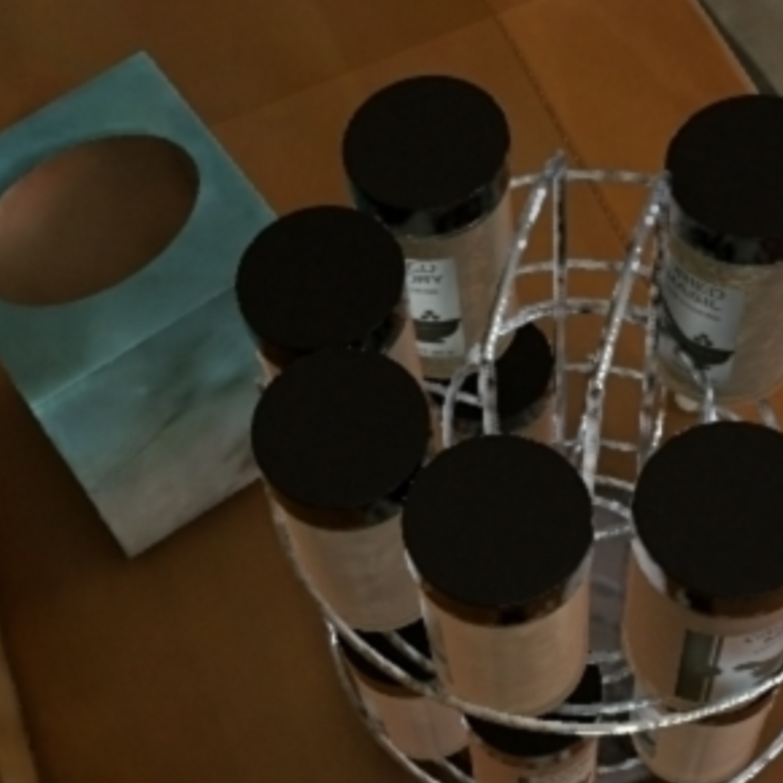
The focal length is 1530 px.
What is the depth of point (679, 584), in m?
0.341
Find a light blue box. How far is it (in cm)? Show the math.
Pixel: (120, 317)
Edges: (10, 379), (272, 212)
Size in pixels = √((272 - 10)² + (379 - 212)²) = 311 px
Physical size ≈ 10.8 cm
Depth = focal length × physical size / size in pixels = 1530 × 10.8 / 311 = 53.1 cm
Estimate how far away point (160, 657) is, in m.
0.609
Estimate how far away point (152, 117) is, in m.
0.559
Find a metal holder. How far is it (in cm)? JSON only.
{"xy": [608, 568], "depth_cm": 58.4}
